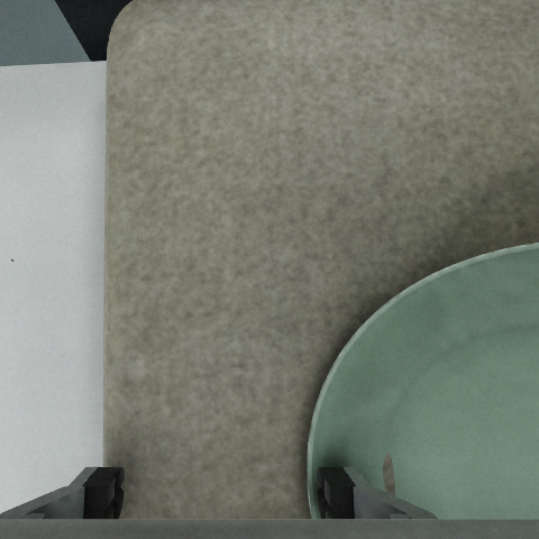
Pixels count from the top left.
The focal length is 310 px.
The side-to-side move that centers the gripper on point (x=47, y=450) is 10.3 centimetres left.
The remaining forward travel before the fingers are even with point (x=47, y=450) is 5.8 centimetres.
